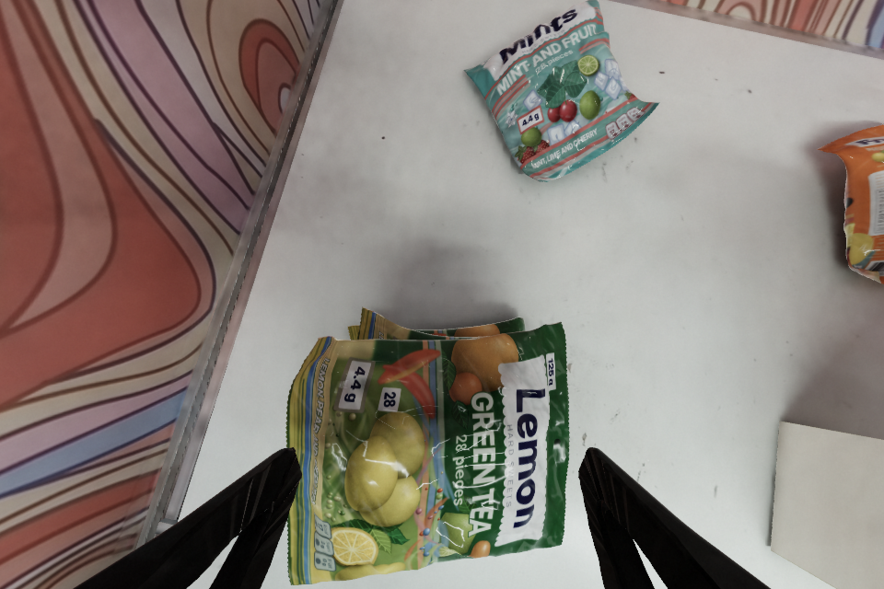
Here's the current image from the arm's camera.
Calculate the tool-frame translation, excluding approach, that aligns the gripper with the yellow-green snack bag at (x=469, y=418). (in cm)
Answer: right 1.2cm, down 1.9cm
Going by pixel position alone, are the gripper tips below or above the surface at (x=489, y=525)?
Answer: above
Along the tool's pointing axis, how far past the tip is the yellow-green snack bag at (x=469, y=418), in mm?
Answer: approximately 39mm
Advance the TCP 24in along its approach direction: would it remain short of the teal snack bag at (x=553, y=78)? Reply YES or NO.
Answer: NO
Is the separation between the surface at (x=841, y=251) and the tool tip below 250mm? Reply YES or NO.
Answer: NO
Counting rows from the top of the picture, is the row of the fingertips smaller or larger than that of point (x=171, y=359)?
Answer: larger
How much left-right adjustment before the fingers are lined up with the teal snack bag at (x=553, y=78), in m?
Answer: right 0.095m
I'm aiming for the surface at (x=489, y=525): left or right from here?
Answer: right
